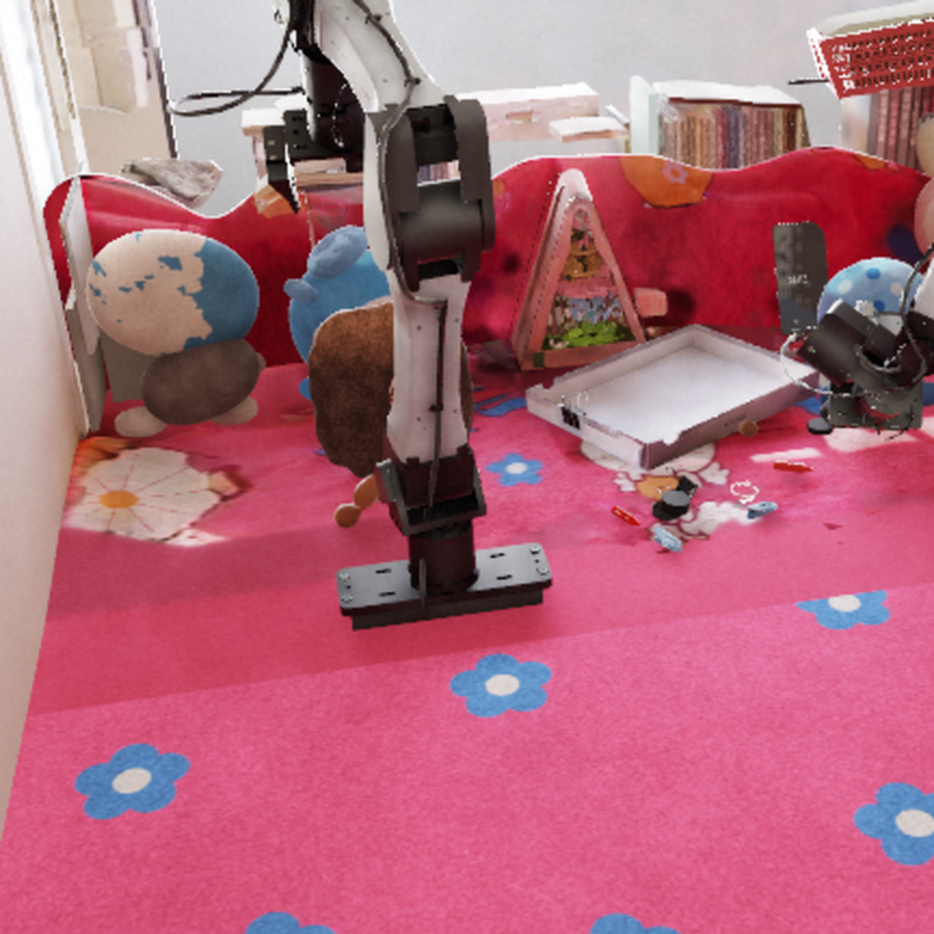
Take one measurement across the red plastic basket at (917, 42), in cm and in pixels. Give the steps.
Actual span ≈ 8.4 cm
Edge pixels: (896, 24), (906, 86)
Apparent span = √((906 − 896)² + (86 − 24)²) = 63 px
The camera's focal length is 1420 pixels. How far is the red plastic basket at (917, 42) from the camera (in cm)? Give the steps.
Distance = focal length × actual span / apparent span = 1420 × 8.4 / 63 = 189.3 cm
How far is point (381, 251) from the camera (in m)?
1.12
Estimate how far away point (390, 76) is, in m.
1.12
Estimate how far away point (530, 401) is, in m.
1.70
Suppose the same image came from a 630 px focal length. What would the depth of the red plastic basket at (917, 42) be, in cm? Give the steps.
Distance = focal length × actual span / apparent span = 630 × 8.4 / 63 = 84.0 cm
